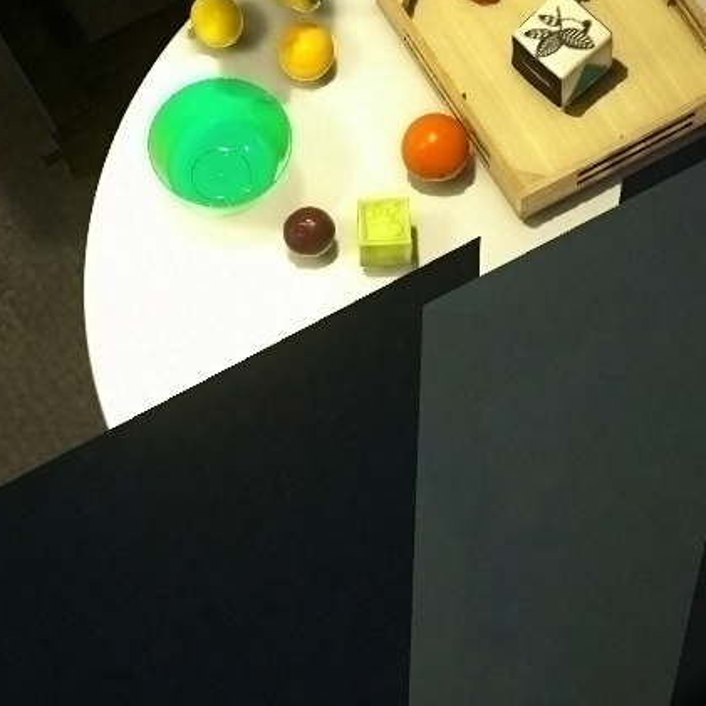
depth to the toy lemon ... 4.3 m.
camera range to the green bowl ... 4.3 m.
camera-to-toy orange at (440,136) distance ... 4.2 m.
